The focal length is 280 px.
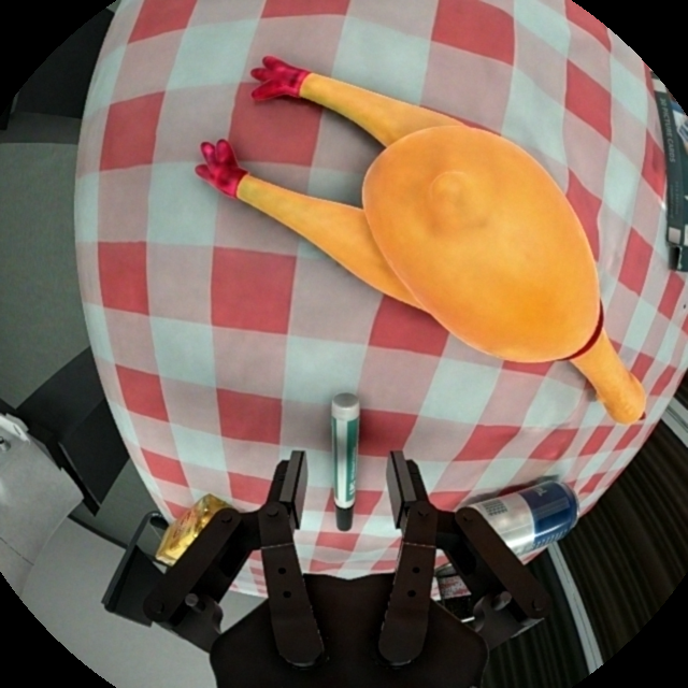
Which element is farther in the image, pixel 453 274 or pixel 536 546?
pixel 536 546

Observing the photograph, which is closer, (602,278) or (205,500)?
(602,278)

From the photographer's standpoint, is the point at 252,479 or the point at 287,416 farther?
the point at 252,479

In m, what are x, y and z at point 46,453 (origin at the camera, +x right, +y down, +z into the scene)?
(-0.364, 0.134, 0.191)

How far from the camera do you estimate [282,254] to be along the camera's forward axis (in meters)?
0.12

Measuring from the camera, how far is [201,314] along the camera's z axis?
0.431 ft

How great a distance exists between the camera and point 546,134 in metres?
0.09

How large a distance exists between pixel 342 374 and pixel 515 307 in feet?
0.33

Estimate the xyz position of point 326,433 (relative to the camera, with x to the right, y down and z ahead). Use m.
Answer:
(-0.011, 0.056, 0.172)

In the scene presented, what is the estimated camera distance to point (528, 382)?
0.15 metres

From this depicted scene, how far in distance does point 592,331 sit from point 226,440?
0.707ft

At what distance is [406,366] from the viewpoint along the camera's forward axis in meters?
0.15

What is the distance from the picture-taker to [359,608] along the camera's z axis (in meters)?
0.06

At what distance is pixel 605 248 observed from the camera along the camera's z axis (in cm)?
11.3

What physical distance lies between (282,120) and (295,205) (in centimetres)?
4.5

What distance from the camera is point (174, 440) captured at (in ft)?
0.58

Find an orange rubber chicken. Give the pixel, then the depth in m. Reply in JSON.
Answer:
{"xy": [491, 247], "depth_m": 0.060}

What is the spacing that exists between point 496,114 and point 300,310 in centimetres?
13.5
